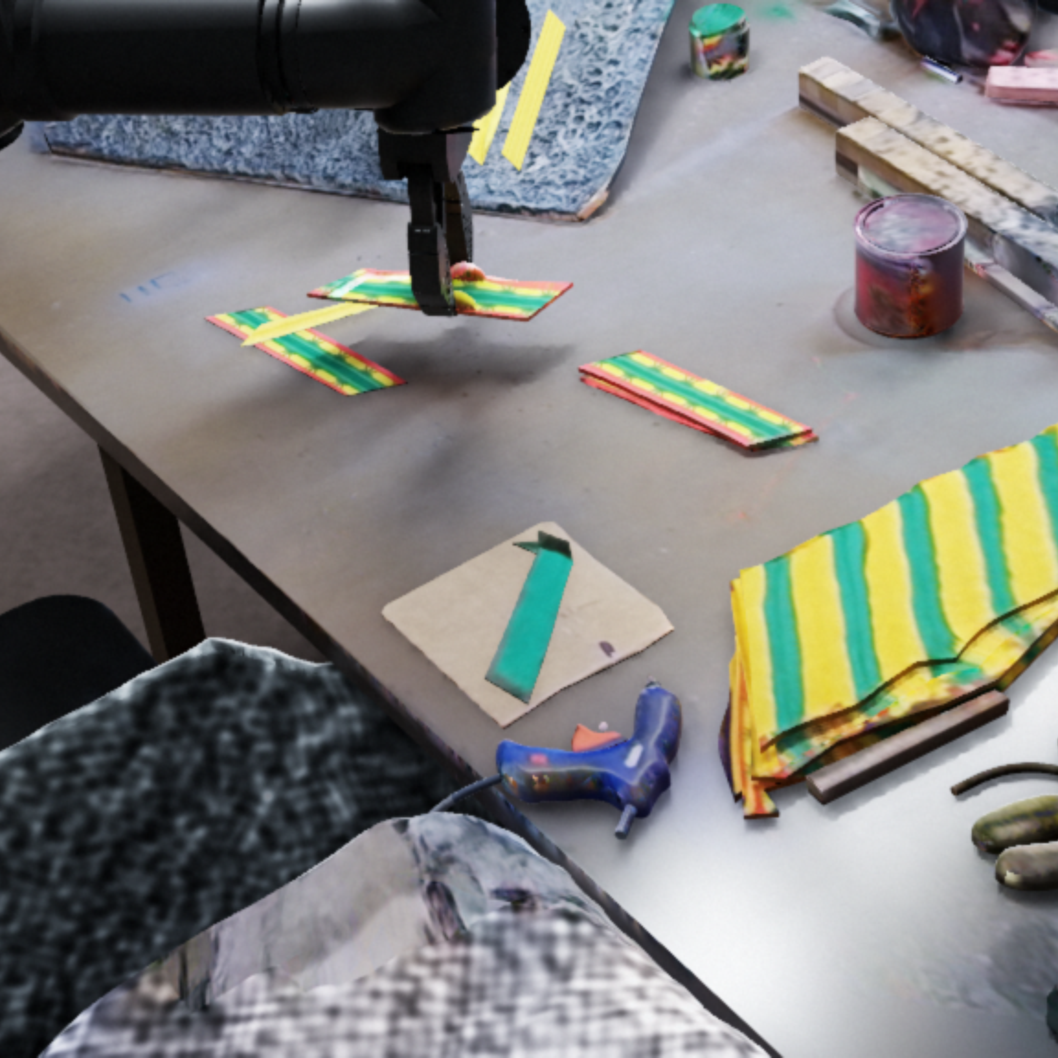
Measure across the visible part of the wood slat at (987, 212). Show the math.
True size ~ 5.0 cm
Edges: (968, 245), (999, 194)
Apparent size = sqrt((999 - 968)**2 + (245 - 194)**2) = 60 px
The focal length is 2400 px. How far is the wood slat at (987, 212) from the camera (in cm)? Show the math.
Distance from the camera = focal length * true size / apparent size = 2400 * 5.0 / 60 = 200.0 cm
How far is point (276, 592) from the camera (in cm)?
179.3
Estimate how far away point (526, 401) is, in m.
1.939
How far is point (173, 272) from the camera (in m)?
2.116
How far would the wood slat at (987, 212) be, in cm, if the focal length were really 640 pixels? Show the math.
Distance from the camera = focal length * true size / apparent size = 640 * 5.0 / 60 = 53.3 cm
